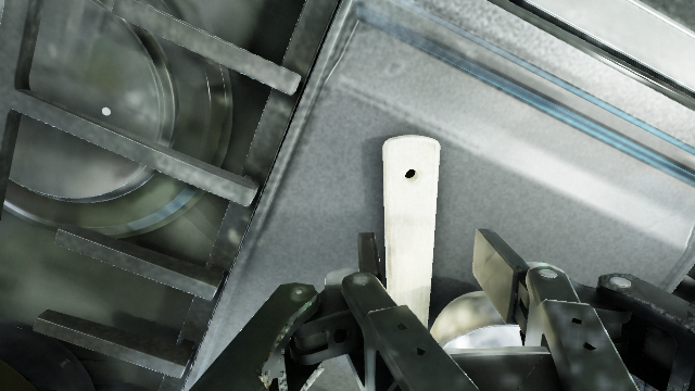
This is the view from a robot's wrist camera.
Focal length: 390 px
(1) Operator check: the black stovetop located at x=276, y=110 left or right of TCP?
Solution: It's left for the black stovetop located at x=276, y=110.
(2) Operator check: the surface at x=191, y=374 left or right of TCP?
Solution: It's left for the surface at x=191, y=374.
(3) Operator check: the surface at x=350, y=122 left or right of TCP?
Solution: It's left for the surface at x=350, y=122.
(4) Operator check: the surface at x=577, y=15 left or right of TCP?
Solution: It's right for the surface at x=577, y=15.
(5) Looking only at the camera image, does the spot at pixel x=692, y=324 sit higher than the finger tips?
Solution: No.
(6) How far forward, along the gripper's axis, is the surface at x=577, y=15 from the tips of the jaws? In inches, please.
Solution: Still 2.1 in.
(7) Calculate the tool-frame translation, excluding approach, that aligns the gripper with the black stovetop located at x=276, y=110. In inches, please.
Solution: The gripper should go 2.7 in to the left and 2.1 in up.
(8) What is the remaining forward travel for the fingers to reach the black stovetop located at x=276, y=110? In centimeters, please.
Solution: About 5.5 cm.
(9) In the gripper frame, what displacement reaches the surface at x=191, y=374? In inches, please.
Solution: Using the gripper's own axes, the move from the fingertips to the surface at x=191, y=374 is 4.9 in to the left, 3.8 in down and 1.4 in forward.
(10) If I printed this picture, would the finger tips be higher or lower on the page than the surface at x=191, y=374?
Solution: The finger tips are higher in the picture.
